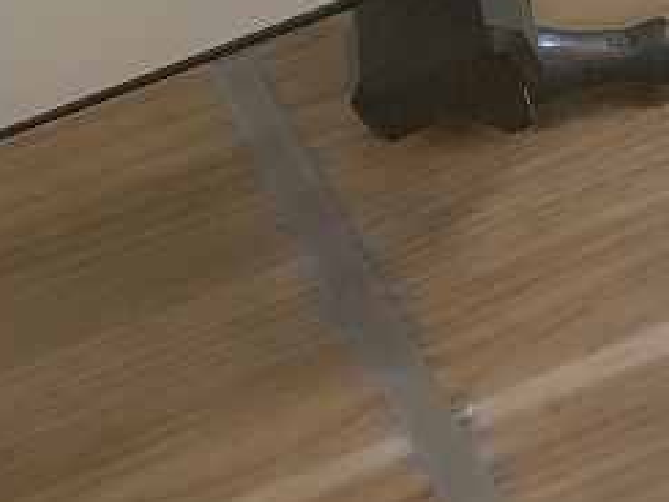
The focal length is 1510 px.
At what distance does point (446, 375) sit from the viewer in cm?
53.5

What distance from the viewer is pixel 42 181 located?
0.628 meters

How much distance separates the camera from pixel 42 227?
61.1cm

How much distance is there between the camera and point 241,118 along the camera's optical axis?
0.634 m

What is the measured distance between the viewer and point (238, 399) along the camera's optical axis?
542 millimetres

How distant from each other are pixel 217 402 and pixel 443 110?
13.7 cm

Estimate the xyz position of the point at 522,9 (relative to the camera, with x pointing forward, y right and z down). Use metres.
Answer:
(0.490, 0.061, -0.078)

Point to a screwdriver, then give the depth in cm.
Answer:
[569,64], 59.0 cm

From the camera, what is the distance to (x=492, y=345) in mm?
541

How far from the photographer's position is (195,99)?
646 mm

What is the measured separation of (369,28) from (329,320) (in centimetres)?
11.7

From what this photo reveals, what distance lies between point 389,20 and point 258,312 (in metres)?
0.130

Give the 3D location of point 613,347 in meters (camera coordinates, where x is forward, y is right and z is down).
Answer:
(0.532, 0.098, 0.034)

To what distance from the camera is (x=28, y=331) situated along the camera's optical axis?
22.71 inches
